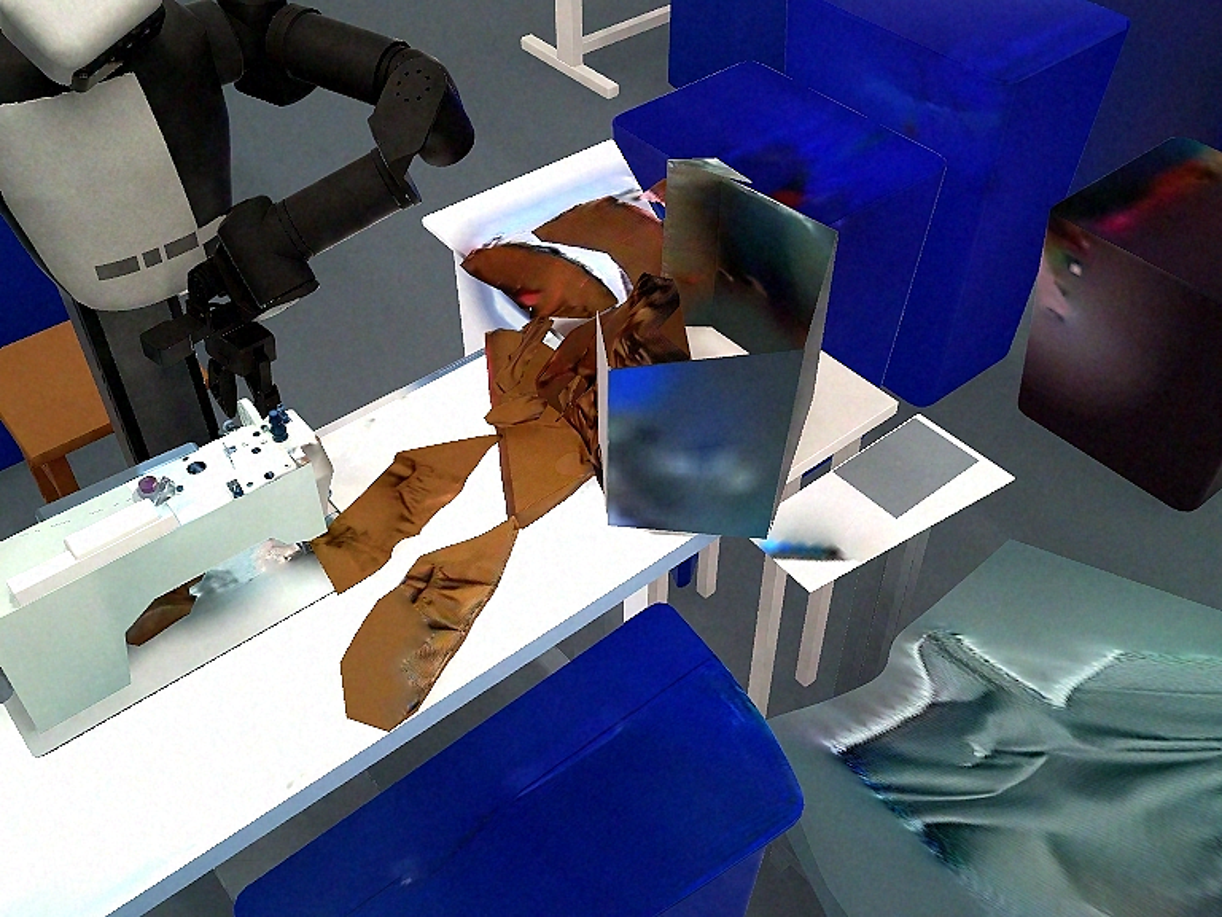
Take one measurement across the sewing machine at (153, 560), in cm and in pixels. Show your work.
True size ~ 26.2 cm
Edges: (107, 477), (211, 661)
Apparent size = sqrt((211 - 107)**2 + (661 - 477)**2) = 211 px
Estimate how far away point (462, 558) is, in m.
1.632
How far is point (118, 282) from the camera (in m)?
1.550
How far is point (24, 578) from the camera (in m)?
1.326
